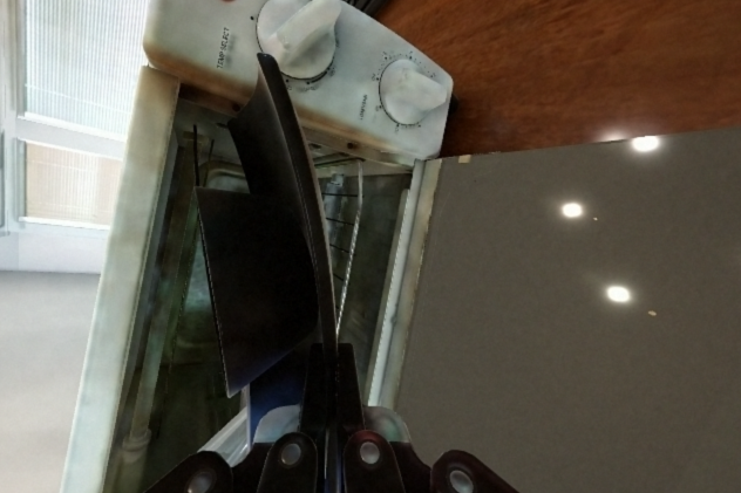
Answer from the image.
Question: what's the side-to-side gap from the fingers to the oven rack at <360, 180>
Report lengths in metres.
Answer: 0.020 m to the right.

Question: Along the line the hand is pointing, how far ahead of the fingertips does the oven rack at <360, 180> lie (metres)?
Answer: About 0.088 m.

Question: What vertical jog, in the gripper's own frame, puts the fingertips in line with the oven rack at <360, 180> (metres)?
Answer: 0.068 m up.

